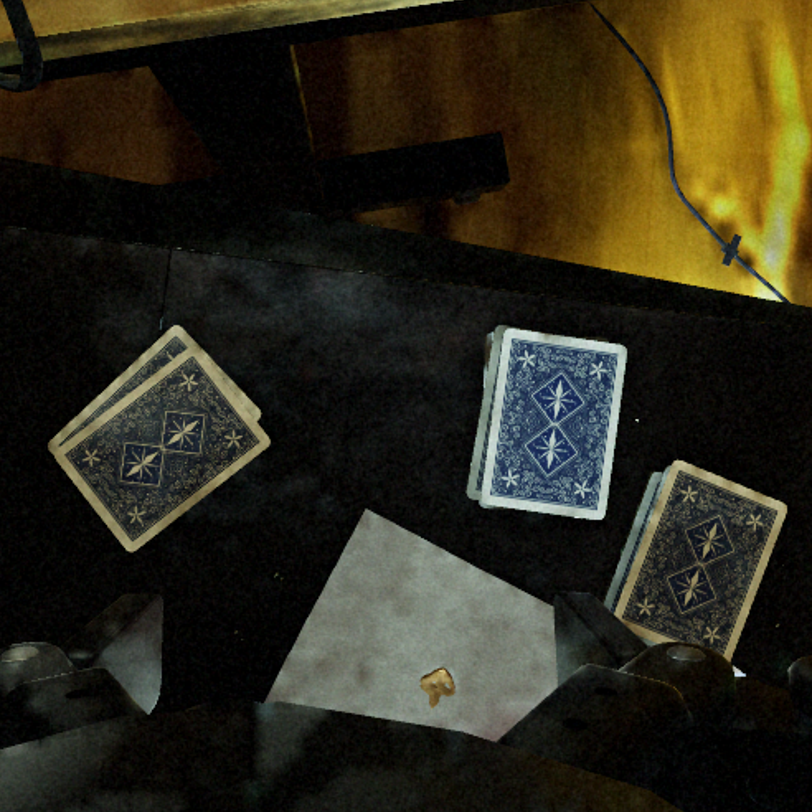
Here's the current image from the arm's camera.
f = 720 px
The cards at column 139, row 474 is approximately 92 millimetres in width.
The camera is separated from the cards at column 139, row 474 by 357 millimetres.
